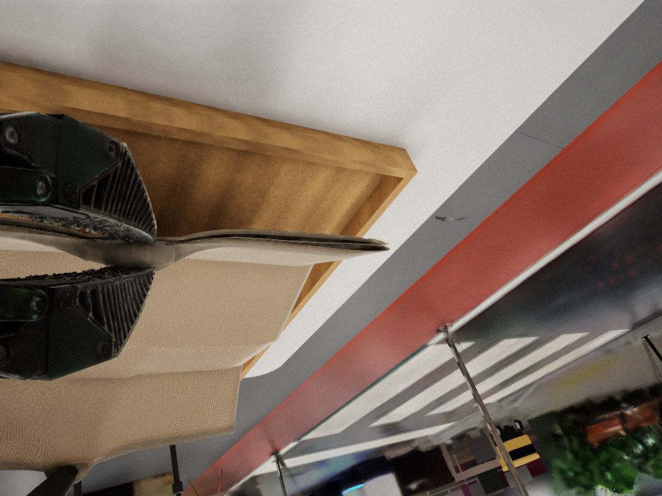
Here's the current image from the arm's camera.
* **viewer distance to the wooden tray located at [126, 116]:** 24.2 cm
* **the surface at [124, 282] vs the surface at [428, 53] nearer camera:** the surface at [124, 282]
* **the surface at [175, 412] z distance from camera:** 43.1 cm
* **viewer distance to the surface at [568, 31]:** 32.0 cm
* **the surface at [256, 271] distance from lens:** 32.5 cm
* **the surface at [239, 273] distance from lens:** 32.0 cm
